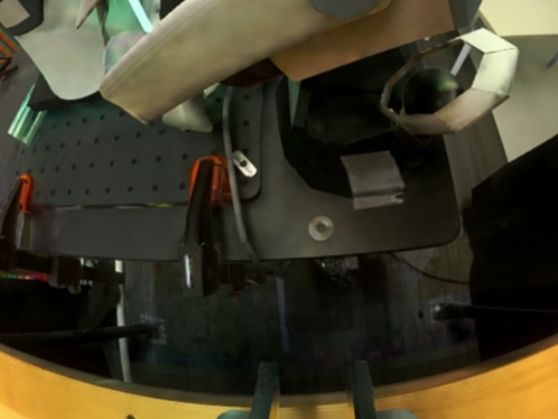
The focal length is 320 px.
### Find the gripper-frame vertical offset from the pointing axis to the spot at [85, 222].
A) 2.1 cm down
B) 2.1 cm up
B) 2.1 cm up

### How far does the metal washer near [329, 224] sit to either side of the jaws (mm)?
11 mm right

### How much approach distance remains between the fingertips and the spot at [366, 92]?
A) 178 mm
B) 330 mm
A) 178 mm

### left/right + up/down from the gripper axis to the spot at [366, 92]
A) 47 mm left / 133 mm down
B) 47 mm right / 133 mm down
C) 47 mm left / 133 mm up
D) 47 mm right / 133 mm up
D) 47 mm right / 133 mm up

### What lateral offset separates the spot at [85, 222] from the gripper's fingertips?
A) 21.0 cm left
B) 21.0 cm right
A) 21.0 cm left

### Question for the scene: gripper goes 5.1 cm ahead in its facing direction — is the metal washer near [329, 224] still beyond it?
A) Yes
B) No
A) Yes

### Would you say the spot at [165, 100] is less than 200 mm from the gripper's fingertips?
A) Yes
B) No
A) Yes

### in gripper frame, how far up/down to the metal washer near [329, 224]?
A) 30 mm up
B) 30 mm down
A) 30 mm up

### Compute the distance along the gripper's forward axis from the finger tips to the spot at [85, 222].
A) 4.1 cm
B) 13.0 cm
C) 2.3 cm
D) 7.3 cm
B) 13.0 cm

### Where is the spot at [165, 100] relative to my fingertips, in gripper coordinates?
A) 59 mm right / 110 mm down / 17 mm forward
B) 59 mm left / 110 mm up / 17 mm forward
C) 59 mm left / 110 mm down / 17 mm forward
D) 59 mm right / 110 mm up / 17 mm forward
B) 59 mm left / 110 mm up / 17 mm forward

